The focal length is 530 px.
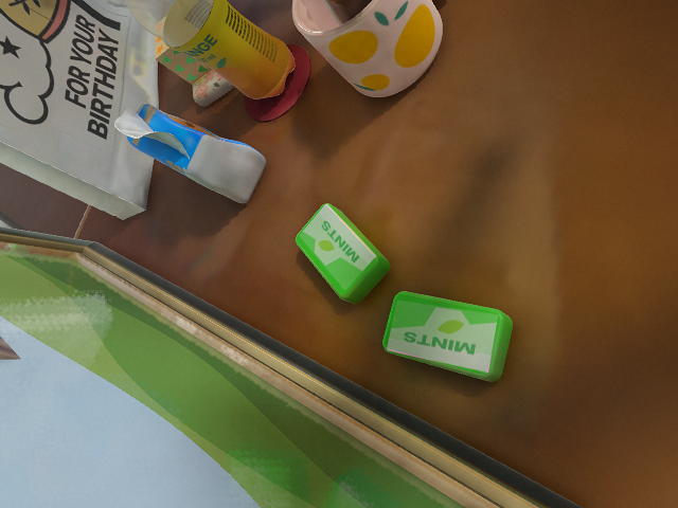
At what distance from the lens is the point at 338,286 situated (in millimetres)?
417

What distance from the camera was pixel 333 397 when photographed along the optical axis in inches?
14.79

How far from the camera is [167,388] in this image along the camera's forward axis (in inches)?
12.71

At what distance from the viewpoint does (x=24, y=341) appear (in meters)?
0.327

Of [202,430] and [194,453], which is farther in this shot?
[202,430]

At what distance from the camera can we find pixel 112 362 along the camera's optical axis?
337 mm

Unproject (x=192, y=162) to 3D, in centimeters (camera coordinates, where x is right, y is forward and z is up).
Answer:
(-13.5, 47.8, 8.4)

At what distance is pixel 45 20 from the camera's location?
58.9cm

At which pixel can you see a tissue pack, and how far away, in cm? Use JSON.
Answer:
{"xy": [221, 168], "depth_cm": 49.1}

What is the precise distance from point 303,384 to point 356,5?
282 millimetres

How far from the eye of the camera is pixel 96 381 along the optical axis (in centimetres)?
30.2

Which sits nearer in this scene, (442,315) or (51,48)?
(442,315)

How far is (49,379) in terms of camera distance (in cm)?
28.6

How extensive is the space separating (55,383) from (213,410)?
8.8 centimetres

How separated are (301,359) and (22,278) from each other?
0.863 ft

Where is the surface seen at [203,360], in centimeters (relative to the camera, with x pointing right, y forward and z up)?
(-10.3, 39.6, -8.1)

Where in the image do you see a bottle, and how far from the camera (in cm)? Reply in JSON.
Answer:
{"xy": [244, 43], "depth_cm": 48.9}

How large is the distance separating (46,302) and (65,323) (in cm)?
5.0
